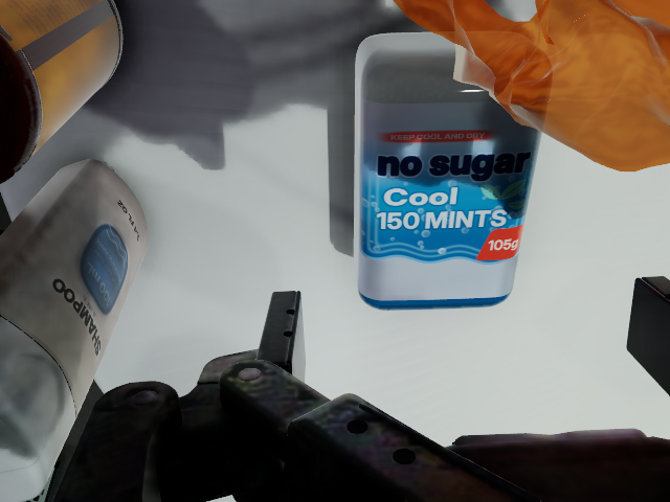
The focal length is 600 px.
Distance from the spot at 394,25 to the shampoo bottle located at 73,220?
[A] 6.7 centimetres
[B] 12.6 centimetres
B
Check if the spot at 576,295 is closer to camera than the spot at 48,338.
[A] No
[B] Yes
A
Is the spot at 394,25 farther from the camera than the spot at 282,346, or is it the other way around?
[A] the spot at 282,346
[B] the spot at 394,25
B
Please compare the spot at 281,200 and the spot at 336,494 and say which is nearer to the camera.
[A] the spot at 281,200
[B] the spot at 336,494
B
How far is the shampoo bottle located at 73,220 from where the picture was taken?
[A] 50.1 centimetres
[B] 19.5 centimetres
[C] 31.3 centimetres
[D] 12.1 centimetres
B
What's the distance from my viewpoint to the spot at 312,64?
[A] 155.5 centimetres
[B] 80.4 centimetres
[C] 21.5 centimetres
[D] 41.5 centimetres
C
